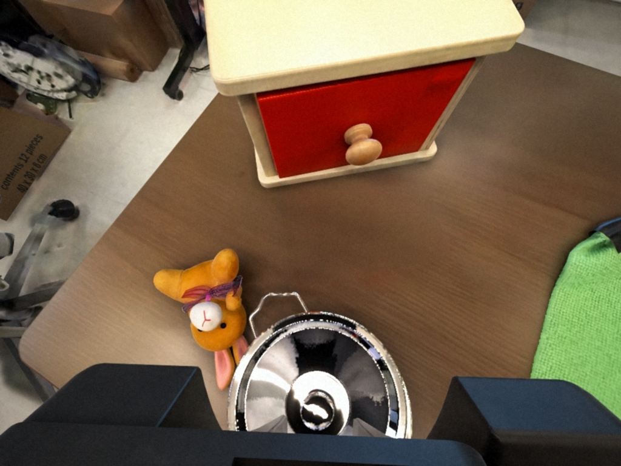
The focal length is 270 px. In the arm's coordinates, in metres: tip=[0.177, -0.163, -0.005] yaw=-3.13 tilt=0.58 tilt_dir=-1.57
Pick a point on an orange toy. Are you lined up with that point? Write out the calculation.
Orange toy: pixel (210, 314)
Where the gripper would land: (320, 422)
Offset right in the image ≈ -0.066 m
Offset up in the image ≈ 0.052 m
Image right, in the arm's axes = (cos(yaw), sin(yaw)) = (cos(-3.13), sin(-3.13)) = (-1.000, -0.012)
Image up, in the arm's axes = (-sin(yaw), cos(yaw)) = (0.012, -1.000)
Move = offset right × image right + offset up × image up = -0.066 × (-1.000, -0.012) + 0.052 × (0.012, -1.000) = (0.067, -0.051) m
New position = tip + move = (0.177, -0.163) + (0.067, -0.051) = (0.244, -0.214) m
Length of the move = √(0.067² + (-0.051)²) = 0.084 m
Lined up (within 0.02 m)? 0.084 ≥ 0.02, so no
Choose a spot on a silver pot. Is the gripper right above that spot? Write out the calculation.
Silver pot: pixel (253, 314)
Where the gripper would land: (320, 422)
Offset right in the image ≈ -0.042 m
Offset up in the image ≈ 0.051 m
Image right, in the arm's axes = (cos(yaw), sin(yaw)) = (cos(-3.13), sin(-3.13)) = (-1.000, -0.012)
Image up, in the arm's axes = (-sin(yaw), cos(yaw)) = (0.012, -1.000)
Move = offset right × image right + offset up × image up = -0.042 × (-1.000, -0.012) + 0.051 × (0.012, -1.000) = (0.043, -0.050) m
New position = tip + move = (0.177, -0.163) + (0.043, -0.050) = (0.220, -0.213) m
Length of the move = √(0.043² + (-0.050)²) = 0.066 m
Lined up (within 0.02 m)? 0.066 ≥ 0.02, so no
